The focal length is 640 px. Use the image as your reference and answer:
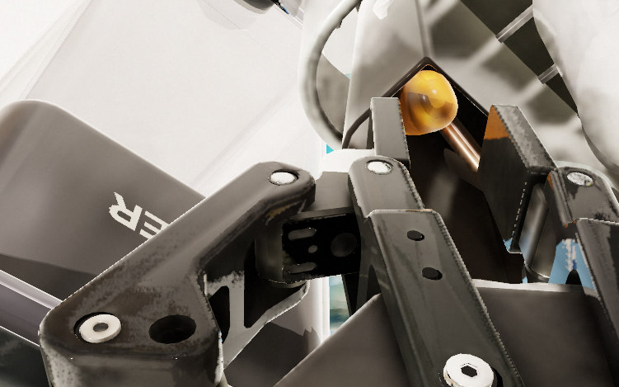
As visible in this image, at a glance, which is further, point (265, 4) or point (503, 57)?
point (265, 4)

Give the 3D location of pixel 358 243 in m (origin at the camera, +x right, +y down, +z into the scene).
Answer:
(0.010, 0.010, 0.124)

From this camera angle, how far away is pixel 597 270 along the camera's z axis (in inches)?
3.63

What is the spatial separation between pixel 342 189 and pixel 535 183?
4.1cm

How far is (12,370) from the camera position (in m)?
0.113

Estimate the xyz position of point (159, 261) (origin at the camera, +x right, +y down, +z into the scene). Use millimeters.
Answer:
(-22, 10, 95)

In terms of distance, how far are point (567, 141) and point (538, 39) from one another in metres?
0.105

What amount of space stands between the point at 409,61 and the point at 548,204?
0.072m

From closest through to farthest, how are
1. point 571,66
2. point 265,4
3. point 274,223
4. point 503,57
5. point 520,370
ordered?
1. point 520,370
2. point 274,223
3. point 571,66
4. point 503,57
5. point 265,4

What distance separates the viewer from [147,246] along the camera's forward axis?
0.322ft

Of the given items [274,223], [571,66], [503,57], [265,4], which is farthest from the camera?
[265,4]

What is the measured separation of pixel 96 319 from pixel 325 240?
0.050 meters

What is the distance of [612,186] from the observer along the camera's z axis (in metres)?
0.133

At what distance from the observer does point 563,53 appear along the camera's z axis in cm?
22.4

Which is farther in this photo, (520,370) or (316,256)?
(316,256)

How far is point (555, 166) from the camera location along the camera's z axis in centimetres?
13.4

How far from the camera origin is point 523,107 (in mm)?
227

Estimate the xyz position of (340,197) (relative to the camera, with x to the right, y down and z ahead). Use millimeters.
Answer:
(6, 1, 124)

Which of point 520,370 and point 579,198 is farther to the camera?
point 579,198

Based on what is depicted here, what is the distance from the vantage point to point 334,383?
0.080 m

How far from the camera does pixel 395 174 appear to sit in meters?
0.122

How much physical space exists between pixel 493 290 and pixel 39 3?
1.050 feet
